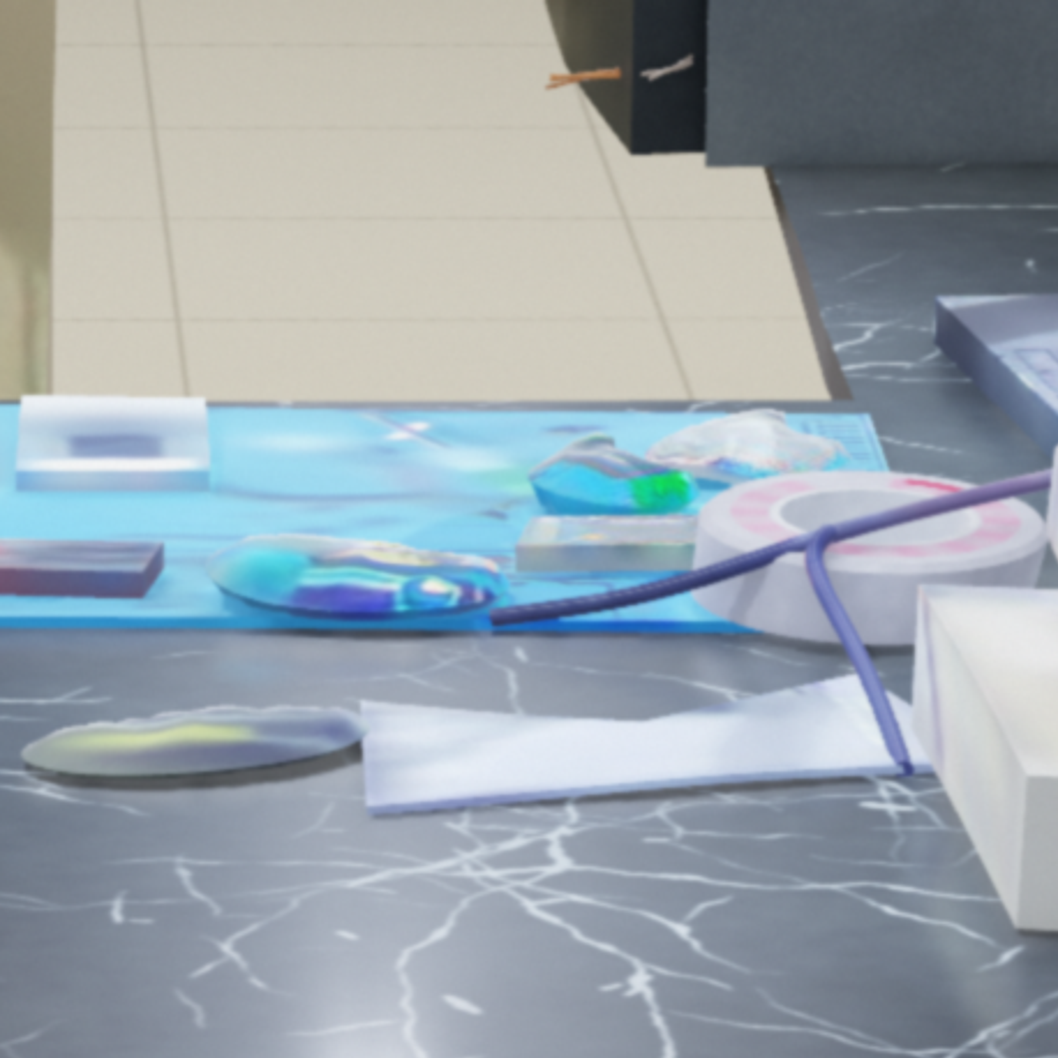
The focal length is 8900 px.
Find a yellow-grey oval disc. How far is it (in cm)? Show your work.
Pixel: (153, 756)
Edges: (24, 759), (369, 725)
Size in the image = sqrt((369 - 24)^2 + (759 - 725)^2) = 347 px
True size ≈ 11.9 cm
Distance from the camera = focal length * true size / size in the image = 8900 * 11.9 / 347 = 305.2 cm
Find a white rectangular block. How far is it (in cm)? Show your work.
Pixel: (77, 453)
Edges: (19, 443), (207, 443)
Size in the image = 207 - 19 = 188 px
True size ≈ 7.1 cm
Distance from the camera = focal length * true size / size in the image = 8900 * 7.1 / 188 = 336.1 cm
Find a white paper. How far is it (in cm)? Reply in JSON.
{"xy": [832, 714], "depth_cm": 300.6}
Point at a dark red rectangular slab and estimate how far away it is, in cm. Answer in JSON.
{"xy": [38, 578], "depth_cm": 314.7}
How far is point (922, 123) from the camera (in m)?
3.915
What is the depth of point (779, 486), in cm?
318.2
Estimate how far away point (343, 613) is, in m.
3.112
